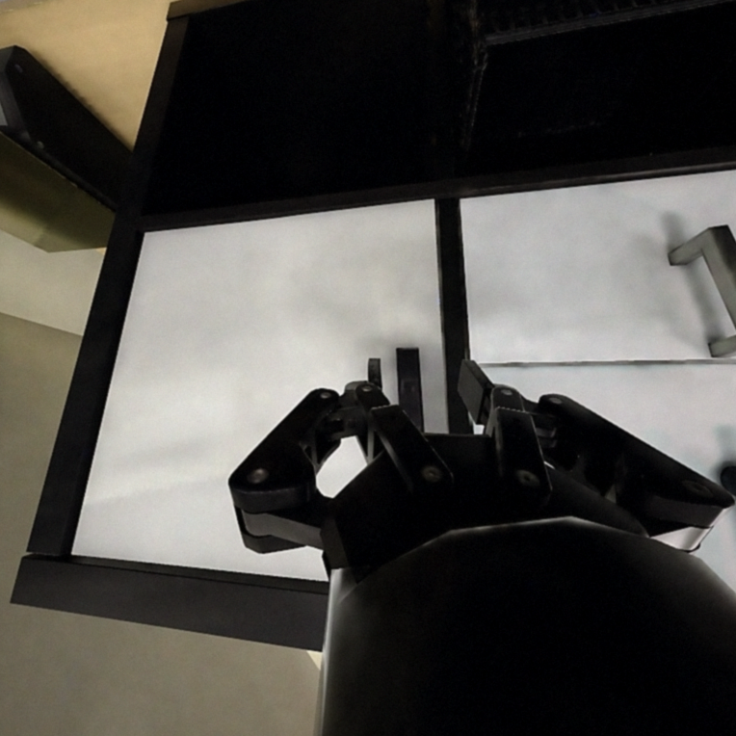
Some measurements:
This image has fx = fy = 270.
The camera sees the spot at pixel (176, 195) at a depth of 37 cm.
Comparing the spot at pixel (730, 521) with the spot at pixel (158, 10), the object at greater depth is the spot at pixel (158, 10).
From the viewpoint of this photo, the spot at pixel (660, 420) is 20 cm away.
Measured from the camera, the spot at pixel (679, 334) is 21 cm away.
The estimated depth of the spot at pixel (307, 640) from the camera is 20 cm.
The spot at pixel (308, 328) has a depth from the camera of 25 cm.
